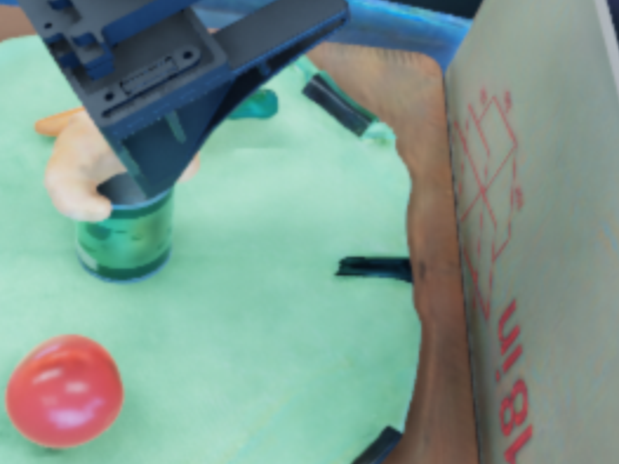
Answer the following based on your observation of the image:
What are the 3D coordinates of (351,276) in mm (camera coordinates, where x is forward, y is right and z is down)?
(528, 23, 23)

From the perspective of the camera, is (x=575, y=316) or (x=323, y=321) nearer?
(x=575, y=316)

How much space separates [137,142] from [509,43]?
226mm

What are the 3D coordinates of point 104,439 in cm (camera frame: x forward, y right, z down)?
(46.4, -8.4, 8.7)

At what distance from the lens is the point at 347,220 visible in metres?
0.550

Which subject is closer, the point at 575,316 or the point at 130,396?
the point at 575,316

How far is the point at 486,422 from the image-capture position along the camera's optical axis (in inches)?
19.09

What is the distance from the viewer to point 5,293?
502 mm

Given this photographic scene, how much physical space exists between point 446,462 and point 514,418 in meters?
0.041

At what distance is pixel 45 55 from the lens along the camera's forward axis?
0.596 metres

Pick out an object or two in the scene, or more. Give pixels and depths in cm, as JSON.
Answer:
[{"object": "red apple", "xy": [71, 392], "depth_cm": 42.9}]

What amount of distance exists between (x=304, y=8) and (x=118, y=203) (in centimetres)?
13.4

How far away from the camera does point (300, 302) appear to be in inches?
20.29

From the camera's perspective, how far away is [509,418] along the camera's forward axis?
1.506 ft

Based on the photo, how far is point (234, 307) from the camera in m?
0.510

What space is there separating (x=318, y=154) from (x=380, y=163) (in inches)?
1.37

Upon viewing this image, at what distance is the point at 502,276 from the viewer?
0.494 meters
